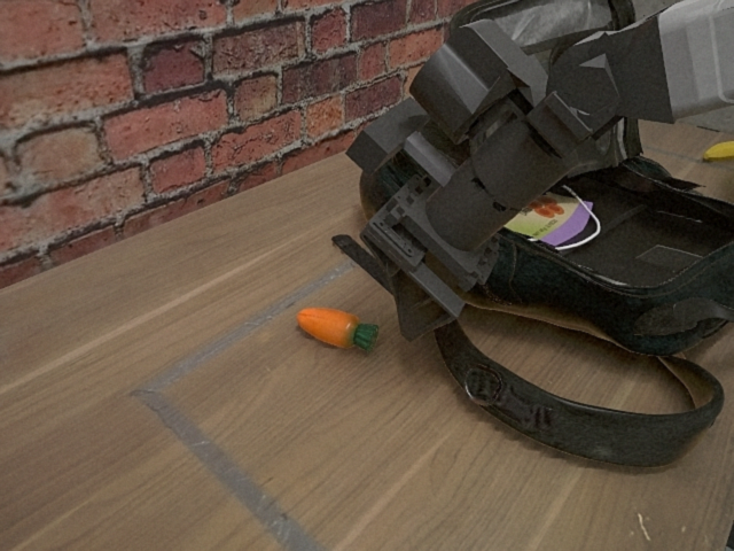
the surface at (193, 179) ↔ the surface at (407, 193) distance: 46 centimeters
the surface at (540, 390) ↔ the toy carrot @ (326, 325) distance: 22 centimeters
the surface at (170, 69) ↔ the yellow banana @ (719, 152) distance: 99 centimeters
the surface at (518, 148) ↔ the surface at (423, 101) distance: 8 centimeters
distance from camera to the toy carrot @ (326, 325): 55 centimeters
